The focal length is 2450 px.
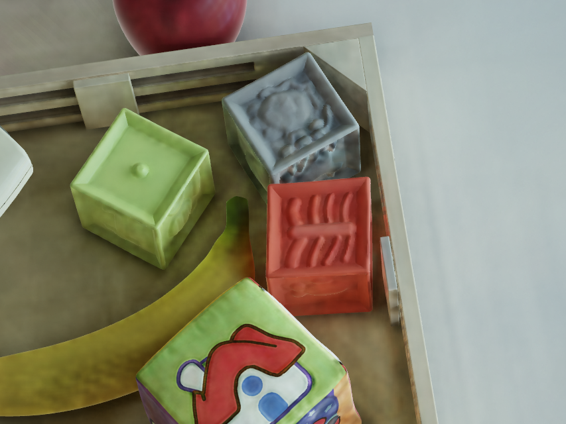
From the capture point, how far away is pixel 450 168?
4.383 ft

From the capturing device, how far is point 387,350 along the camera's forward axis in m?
1.287

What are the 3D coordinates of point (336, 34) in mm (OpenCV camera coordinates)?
(29, -95, 1313)

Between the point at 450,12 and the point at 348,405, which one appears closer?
the point at 348,405

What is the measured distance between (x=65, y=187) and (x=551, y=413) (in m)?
0.292

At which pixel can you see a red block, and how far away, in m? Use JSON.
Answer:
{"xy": [334, 254], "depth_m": 1.258}

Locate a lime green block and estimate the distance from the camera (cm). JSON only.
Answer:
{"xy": [147, 173], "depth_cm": 128.5}

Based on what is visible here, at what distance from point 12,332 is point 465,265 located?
0.802 ft

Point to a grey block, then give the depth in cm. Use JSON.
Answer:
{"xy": [285, 129], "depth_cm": 129.0}

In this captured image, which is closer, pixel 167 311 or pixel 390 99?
pixel 167 311

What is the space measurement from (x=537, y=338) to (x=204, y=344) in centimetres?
19.1

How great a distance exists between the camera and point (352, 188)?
1271 mm

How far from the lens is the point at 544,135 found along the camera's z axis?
1340 mm

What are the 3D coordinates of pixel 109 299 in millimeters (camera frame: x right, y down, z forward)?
(-93, 47, 1310)

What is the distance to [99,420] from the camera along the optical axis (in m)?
1.282

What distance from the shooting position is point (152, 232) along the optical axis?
1.288 metres

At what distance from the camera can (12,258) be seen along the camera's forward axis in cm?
132.5

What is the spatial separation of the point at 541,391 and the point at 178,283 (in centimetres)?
20.2

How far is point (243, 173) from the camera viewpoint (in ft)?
4.386
